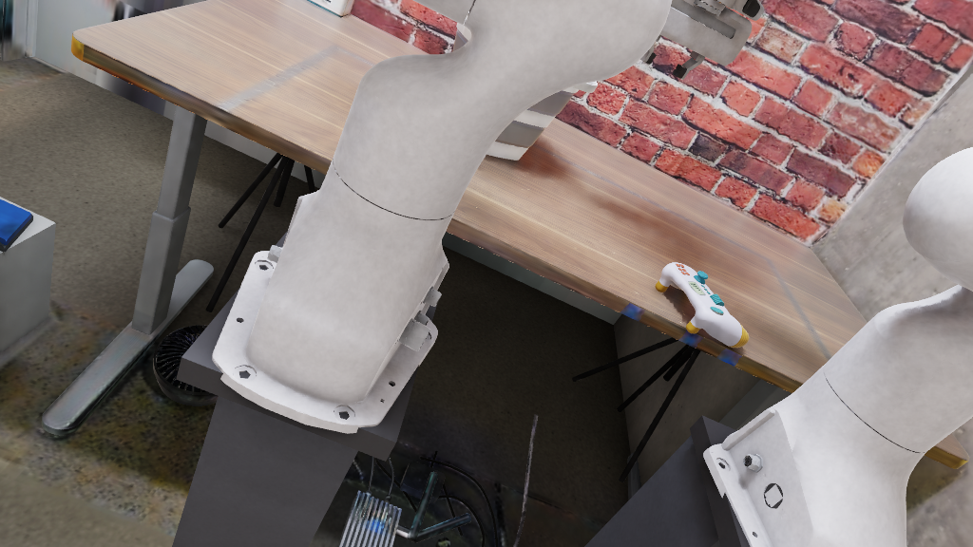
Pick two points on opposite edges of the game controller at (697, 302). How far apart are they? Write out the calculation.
Real size ≈ 15.5 cm
Endpoints: (668, 264), (731, 347)
Apparent size = √((731 - 668)² + (347 - 264)²) = 104 px
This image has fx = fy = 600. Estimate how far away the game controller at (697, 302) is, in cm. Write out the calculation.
Distance from the camera = focal length × real size / apparent size = 600 × 15.5 / 104 = 89.4 cm
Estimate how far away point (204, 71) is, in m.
0.861
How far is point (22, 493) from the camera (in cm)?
113.2
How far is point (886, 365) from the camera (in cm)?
52.5
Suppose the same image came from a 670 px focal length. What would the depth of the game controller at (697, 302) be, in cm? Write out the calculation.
Distance from the camera = focal length × real size / apparent size = 670 × 15.5 / 104 = 99.9 cm
